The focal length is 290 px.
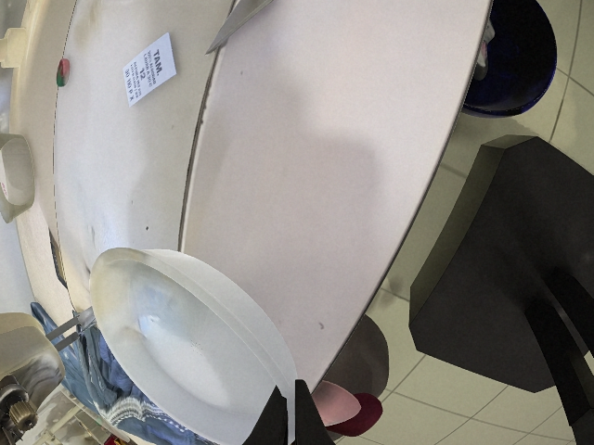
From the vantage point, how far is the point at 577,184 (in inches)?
16.11

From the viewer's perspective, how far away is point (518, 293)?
0.53m

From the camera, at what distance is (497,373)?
23.62 inches

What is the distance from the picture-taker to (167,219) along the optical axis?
0.15 m

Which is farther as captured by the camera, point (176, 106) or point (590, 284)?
point (590, 284)

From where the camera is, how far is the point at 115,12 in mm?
124

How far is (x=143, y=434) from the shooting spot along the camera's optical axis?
223 mm

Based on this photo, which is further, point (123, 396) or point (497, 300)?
point (497, 300)

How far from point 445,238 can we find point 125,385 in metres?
0.74

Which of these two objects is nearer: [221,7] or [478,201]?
[221,7]

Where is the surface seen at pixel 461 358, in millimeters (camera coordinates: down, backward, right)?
(370, -629, 448)

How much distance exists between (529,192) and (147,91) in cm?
66.5

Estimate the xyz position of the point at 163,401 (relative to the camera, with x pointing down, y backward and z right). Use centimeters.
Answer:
(9.8, -12.3, -7.3)

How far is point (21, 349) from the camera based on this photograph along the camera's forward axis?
4.76 inches

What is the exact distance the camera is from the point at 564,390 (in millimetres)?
282

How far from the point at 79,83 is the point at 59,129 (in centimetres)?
5.3

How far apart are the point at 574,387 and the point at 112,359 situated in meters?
0.68
